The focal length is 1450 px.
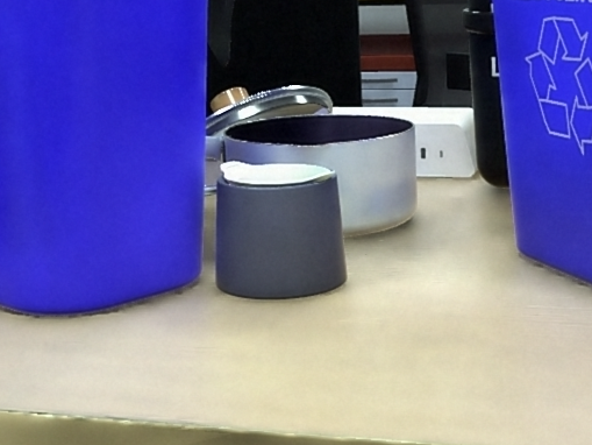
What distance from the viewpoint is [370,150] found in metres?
1.171

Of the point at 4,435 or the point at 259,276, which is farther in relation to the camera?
the point at 259,276

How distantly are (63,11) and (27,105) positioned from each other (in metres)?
0.067

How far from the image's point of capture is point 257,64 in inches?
116.96

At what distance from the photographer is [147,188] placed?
1.009 m

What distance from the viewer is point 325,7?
9.510 ft

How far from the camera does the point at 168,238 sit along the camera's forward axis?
40.59 inches

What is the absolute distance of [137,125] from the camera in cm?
99.3

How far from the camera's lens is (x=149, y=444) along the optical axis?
79.9 cm

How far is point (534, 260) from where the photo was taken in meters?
1.076

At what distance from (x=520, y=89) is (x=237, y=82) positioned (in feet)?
6.491

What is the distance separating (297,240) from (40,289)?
0.180m

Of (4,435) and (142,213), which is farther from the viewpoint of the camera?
(142,213)

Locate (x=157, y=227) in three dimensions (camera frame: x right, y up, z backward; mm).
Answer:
(-97, -4, -1023)

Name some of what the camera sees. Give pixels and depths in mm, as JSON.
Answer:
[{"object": "blue paper recycling bin", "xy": [37, 164], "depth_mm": 965}, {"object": "white cup insert", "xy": [249, 176], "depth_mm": 1070}, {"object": "dark grey cup", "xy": [291, 225], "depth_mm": 1008}]

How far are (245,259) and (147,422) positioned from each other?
0.787 ft

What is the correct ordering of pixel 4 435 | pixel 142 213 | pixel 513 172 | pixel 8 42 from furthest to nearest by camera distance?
pixel 513 172 → pixel 142 213 → pixel 8 42 → pixel 4 435

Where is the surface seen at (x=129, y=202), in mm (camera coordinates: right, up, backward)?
(-115, 14, -1001)
